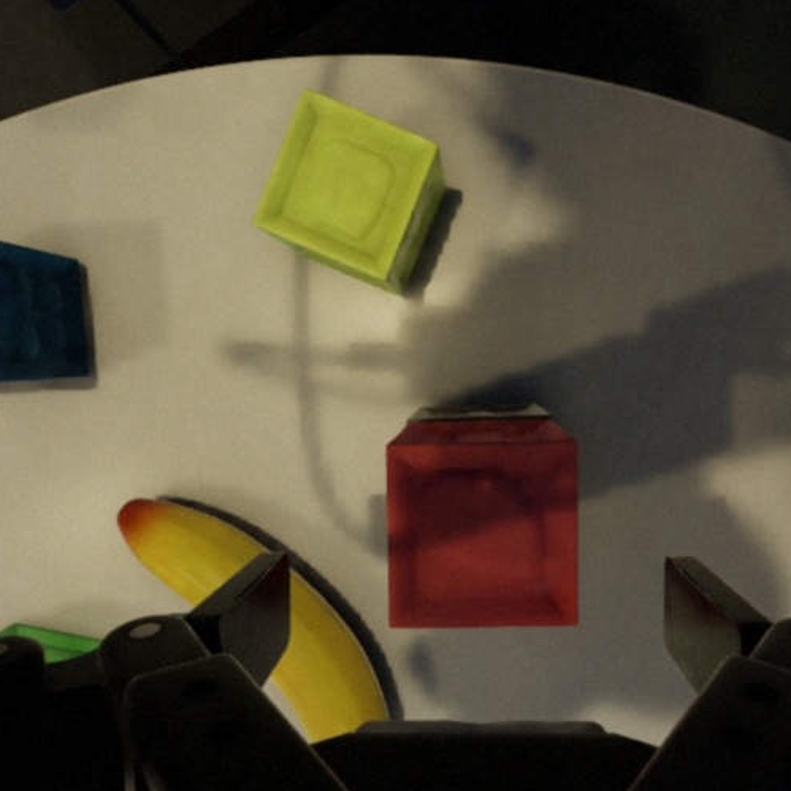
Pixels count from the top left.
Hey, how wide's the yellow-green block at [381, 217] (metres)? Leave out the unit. 0.072
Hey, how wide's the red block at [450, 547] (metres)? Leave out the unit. 0.054
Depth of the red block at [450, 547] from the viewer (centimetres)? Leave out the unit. 15.8
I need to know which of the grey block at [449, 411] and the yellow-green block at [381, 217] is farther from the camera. grey block
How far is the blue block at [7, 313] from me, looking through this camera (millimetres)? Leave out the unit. 221
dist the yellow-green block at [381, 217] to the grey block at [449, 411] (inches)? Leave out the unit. 3.6
